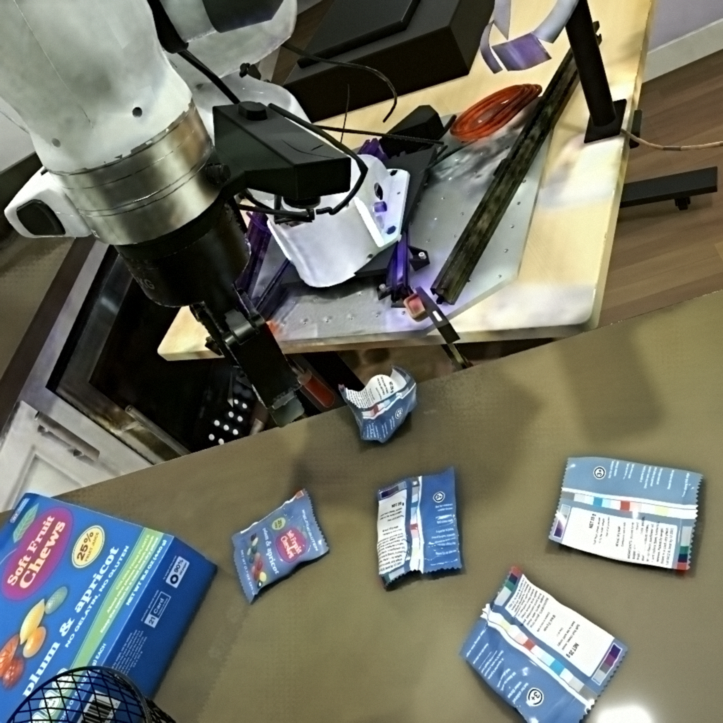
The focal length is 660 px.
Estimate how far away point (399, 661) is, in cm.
43.6
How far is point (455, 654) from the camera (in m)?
0.421
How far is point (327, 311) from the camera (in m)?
0.888
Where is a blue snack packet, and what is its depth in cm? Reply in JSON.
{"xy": [258, 557], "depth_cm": 53.6}
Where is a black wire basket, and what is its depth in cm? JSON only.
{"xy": [129, 683], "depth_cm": 39.2}
